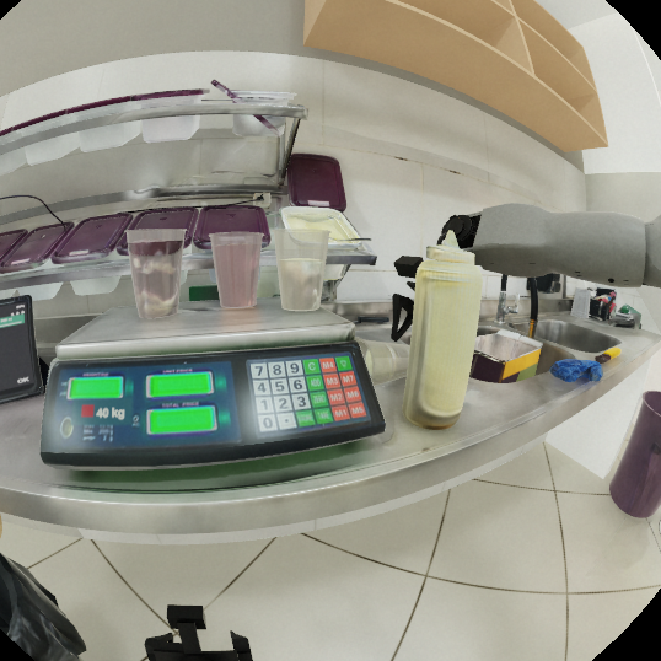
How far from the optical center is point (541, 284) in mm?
965

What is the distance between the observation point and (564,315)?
110.5 centimetres

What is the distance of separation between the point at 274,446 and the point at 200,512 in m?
0.087

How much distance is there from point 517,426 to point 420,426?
127 mm

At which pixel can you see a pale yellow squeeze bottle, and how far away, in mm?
(433, 344), 301 mm

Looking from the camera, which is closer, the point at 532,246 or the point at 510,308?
the point at 532,246

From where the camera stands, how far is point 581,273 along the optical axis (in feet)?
1.025

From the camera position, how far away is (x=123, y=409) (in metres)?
0.211

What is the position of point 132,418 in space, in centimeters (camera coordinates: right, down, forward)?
(-16.8, 7.6, 21.0)

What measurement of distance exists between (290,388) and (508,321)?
0.929m

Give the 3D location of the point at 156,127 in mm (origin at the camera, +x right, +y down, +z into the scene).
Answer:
(-307, -365, 387)

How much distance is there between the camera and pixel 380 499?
0.255 metres

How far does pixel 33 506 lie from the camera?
5.63 inches

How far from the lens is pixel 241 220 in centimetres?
51.3

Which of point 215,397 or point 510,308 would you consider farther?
point 510,308

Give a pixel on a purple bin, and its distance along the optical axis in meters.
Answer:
(614, 482), 0.902 meters

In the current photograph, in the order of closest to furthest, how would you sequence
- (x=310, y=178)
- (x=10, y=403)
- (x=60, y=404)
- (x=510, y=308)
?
(x=60, y=404) < (x=10, y=403) < (x=310, y=178) < (x=510, y=308)

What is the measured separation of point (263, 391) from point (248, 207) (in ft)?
1.476

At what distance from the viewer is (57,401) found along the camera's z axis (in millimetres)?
188
